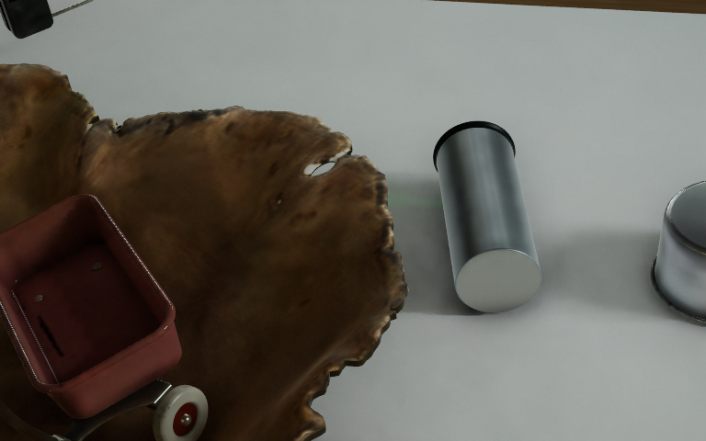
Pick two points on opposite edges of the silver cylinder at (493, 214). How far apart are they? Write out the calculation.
Actual size ≈ 3.2 cm
Edges: (445, 224), (525, 208)
Size in pixels = √((525 - 445)² + (224 - 208)²) = 82 px
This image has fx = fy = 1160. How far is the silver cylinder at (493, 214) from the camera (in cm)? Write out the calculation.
Distance = focal length · actual size / size in pixels = 1160 · 3.2 / 82 = 45.3 cm
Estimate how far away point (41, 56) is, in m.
0.65
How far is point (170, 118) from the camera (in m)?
0.48
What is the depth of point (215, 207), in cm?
46.4
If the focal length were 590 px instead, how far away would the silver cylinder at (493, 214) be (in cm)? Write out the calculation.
Distance = focal length · actual size / size in pixels = 590 · 3.2 / 82 = 23.0 cm
